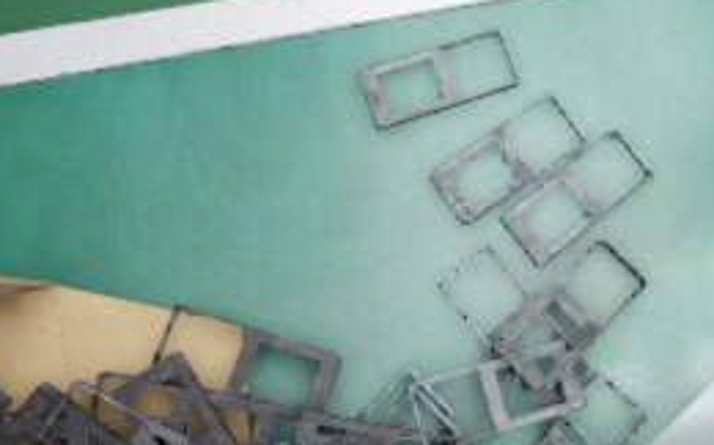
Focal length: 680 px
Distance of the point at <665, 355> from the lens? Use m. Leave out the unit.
0.518
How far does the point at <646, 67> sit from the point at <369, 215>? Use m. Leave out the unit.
0.270
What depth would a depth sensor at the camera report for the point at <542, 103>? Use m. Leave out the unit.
0.548
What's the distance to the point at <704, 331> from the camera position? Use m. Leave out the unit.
0.519
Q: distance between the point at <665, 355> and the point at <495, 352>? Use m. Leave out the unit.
0.139
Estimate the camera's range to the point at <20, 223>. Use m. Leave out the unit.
0.549
